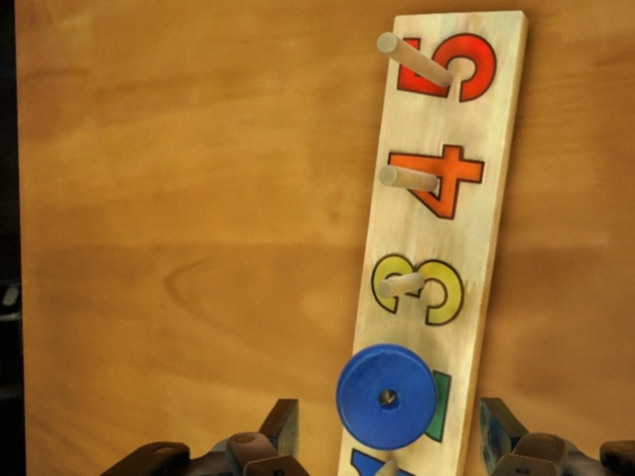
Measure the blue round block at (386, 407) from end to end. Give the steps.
Actual span ≈ 3.8 cm
Opposite edges: (386, 343), (386, 450)
Apparent span = 450 - 343 = 107 px
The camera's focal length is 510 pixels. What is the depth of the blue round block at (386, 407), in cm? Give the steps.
Depth = focal length × actual span / apparent span = 510 × 3.8 / 107 = 18.1 cm
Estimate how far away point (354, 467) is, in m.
0.225
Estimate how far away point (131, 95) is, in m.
0.314
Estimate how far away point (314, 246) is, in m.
0.248
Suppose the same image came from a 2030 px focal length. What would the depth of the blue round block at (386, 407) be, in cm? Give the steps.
Depth = focal length × actual span / apparent span = 2030 × 3.8 / 107 = 72.1 cm
